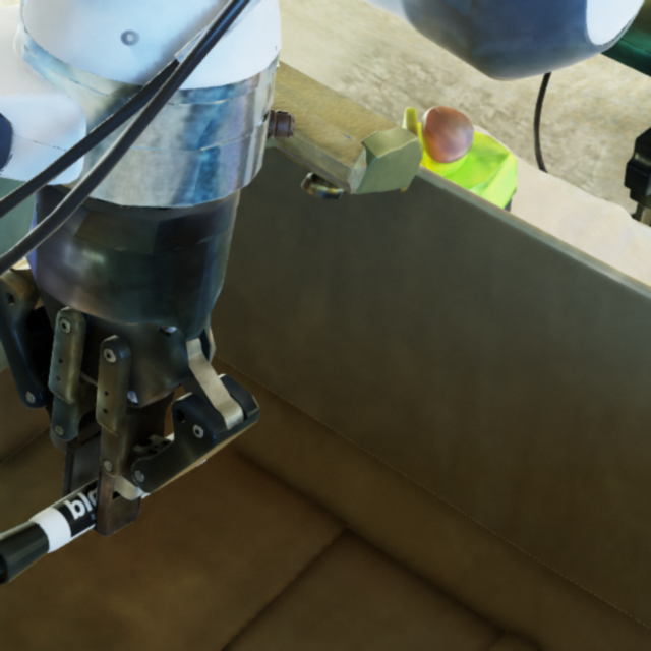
depth from camera for point (x=247, y=133)
Roughly is fine. Spell it out. Answer: Fifty-three centimetres
Can you tell how far point (x=73, y=570) is from the camera? Roughly is fine. Spell it out. Answer: Eighty-two centimetres
Estimate the camera's range to point (x=589, y=73). Roughly is fine. Spell it out. Answer: Two hundred thirty-nine centimetres
Of point (x=629, y=3) and point (x=392, y=571), which is a longer way from the camera? Answer: Point (x=392, y=571)
How far is point (x=291, y=297) from where the picture was taken? Roughly is fine. Spell it out. Answer: Seventy-six centimetres
